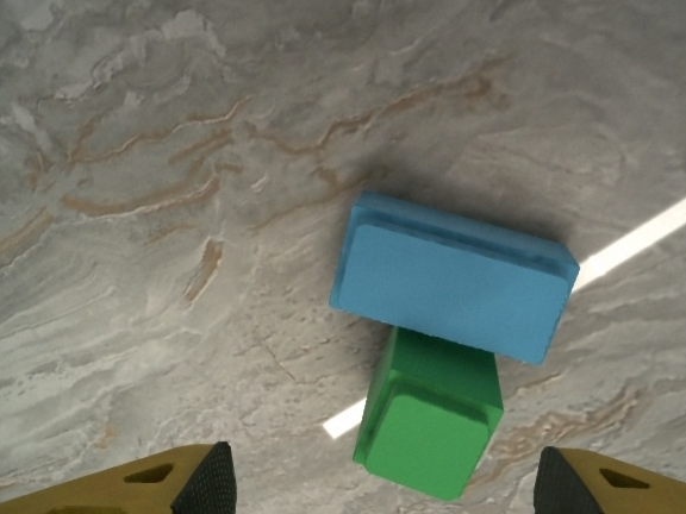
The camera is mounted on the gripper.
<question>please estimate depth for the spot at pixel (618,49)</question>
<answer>0.149 m</answer>
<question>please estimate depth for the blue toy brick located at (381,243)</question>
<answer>0.151 m</answer>
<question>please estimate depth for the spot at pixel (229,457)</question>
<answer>0.093 m</answer>
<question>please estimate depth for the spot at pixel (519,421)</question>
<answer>0.189 m</answer>
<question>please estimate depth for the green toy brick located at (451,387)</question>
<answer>0.148 m</answer>
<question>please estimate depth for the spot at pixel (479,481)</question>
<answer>0.199 m</answer>
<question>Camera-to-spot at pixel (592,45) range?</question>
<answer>0.150 m</answer>
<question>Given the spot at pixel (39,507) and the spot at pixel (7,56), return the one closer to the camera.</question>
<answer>the spot at pixel (39,507)</answer>
